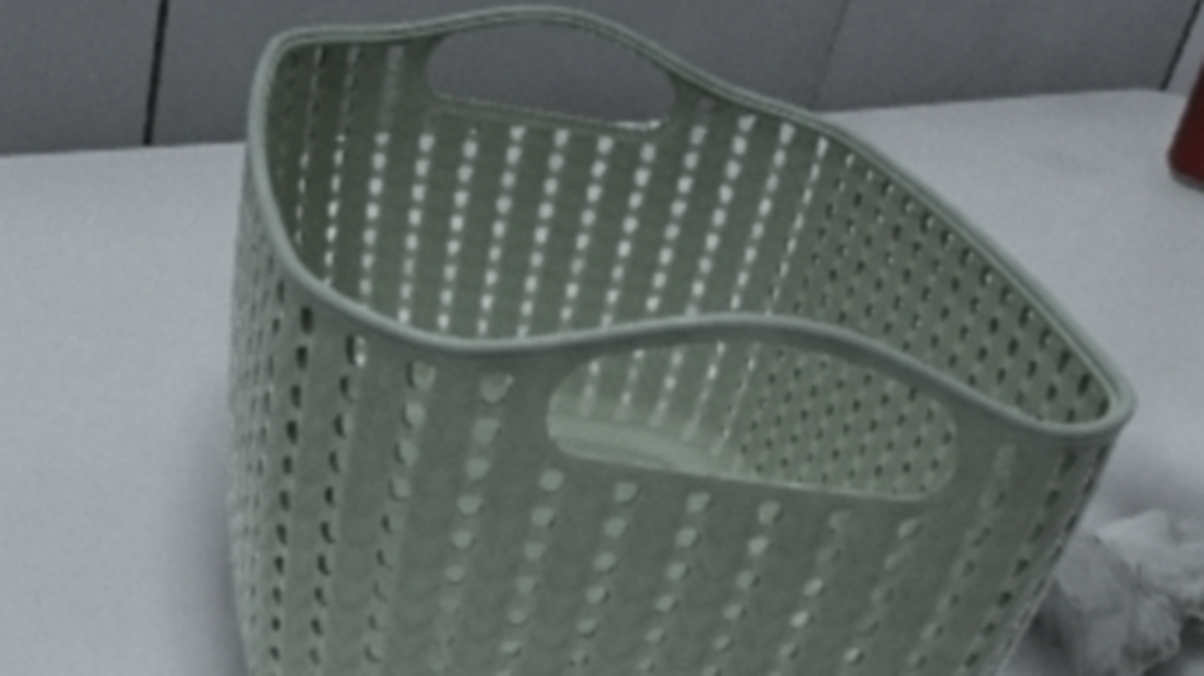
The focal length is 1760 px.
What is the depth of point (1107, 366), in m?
0.297
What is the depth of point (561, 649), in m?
0.278
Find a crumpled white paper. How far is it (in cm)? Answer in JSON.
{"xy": [1111, 576], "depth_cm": 40.4}
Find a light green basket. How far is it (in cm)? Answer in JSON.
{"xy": [883, 460], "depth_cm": 38.5}
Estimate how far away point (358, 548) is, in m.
0.272
